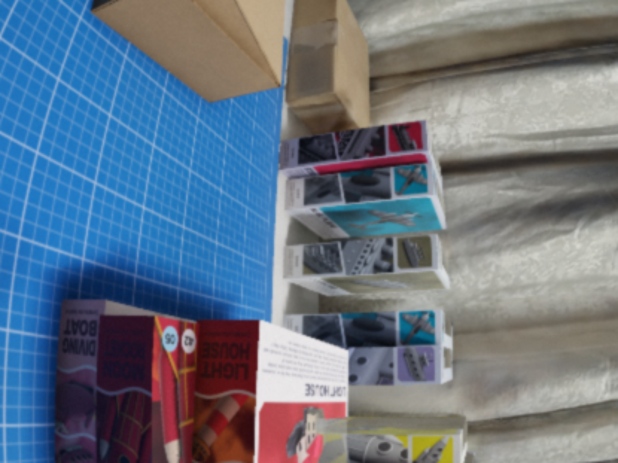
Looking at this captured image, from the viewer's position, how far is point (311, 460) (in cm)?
27.5

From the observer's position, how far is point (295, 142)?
0.559 m

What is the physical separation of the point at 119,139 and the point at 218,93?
0.120m

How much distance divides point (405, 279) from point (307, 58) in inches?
12.36

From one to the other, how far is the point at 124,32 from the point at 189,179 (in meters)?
0.134

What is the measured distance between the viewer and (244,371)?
22.8 cm

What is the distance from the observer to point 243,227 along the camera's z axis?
0.461 metres

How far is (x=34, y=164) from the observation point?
23.3 centimetres

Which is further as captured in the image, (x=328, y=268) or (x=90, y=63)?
(x=328, y=268)

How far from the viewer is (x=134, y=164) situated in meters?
0.317

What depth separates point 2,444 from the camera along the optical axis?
18.8cm

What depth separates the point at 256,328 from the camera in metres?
0.234

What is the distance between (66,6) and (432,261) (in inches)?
16.19

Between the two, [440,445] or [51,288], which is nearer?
[51,288]

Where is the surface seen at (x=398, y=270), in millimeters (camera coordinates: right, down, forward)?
(96, 42, 495)

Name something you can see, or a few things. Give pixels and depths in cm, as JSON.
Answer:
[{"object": "pink figure box", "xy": [81, 368], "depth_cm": 22.6}, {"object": "red orange figure box", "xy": [292, 441], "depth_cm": 25.3}, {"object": "yellow figure box", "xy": [384, 450], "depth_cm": 44.0}, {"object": "olive grey figure box", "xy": [413, 252], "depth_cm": 49.4}, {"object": "teal figure box", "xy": [331, 218], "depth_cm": 59.0}]

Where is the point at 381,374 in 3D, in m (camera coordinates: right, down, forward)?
(0.073, 0.147, 0.459)
